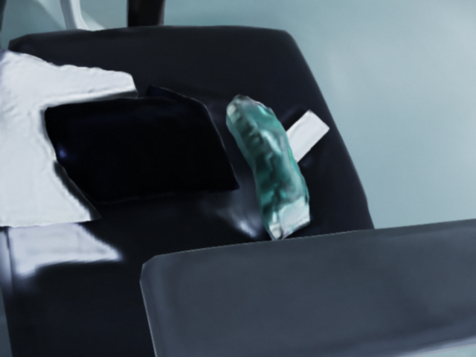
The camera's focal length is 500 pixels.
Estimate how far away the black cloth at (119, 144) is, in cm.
58.8
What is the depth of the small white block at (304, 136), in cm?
71.4
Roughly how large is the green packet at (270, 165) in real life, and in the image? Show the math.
Real span ≈ 18.5 cm
Edges: (245, 96), (294, 231)
Span in pixels = sqrt((294 - 245)^2 + (231 - 96)^2) = 144 px
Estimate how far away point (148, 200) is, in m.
0.60
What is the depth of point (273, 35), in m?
0.81
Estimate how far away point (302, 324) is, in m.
0.26
